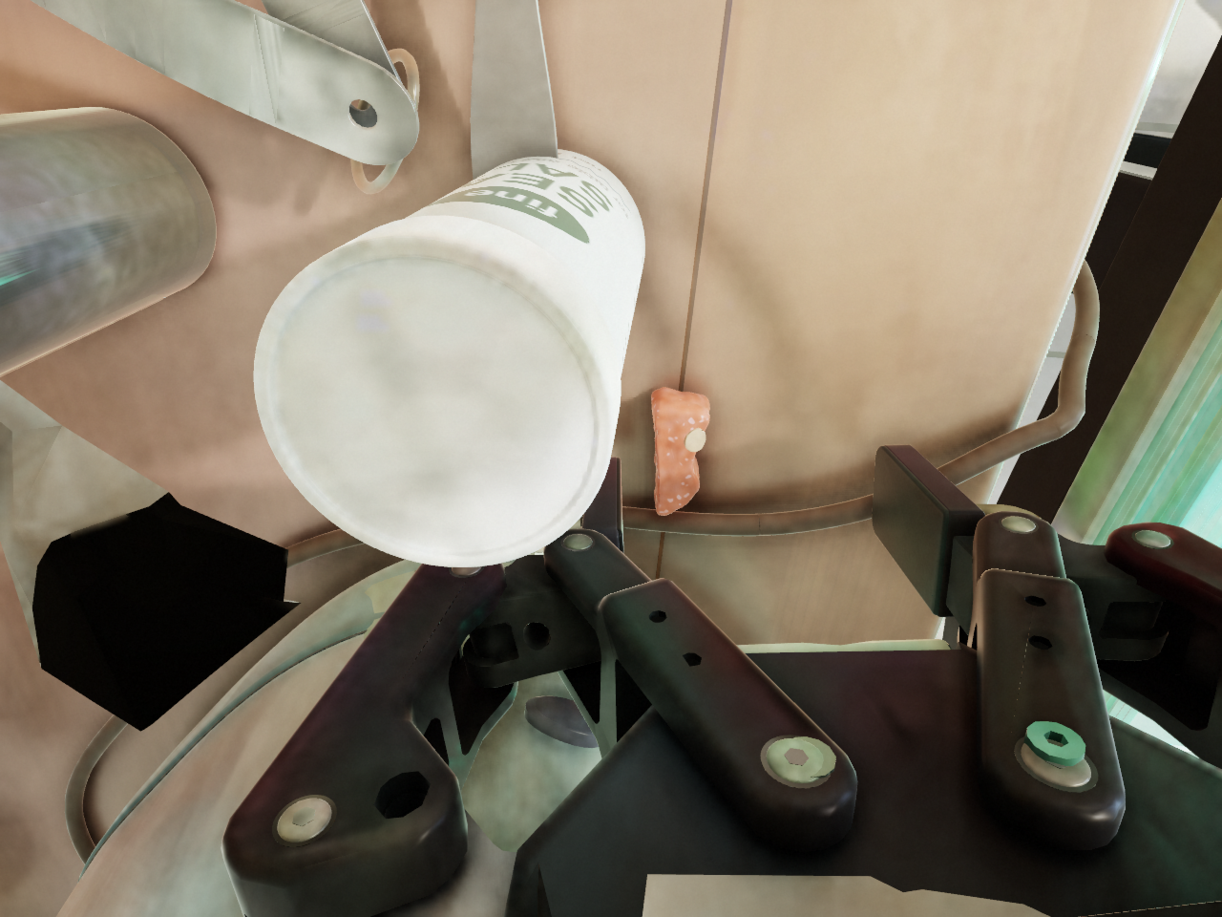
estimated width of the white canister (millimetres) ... 55
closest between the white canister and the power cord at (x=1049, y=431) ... white canister
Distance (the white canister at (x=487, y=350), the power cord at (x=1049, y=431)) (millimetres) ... 149
